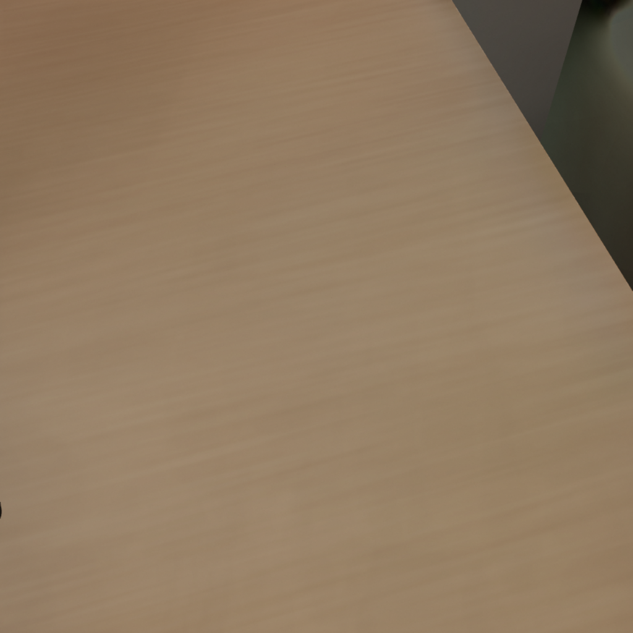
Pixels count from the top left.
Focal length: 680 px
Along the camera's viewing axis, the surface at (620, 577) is 31.6 cm out.
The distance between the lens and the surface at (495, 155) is 45.5 cm.
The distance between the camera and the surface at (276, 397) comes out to 37.3 cm.
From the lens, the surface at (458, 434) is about 35.6 cm away.
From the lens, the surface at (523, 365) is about 37.4 cm away.
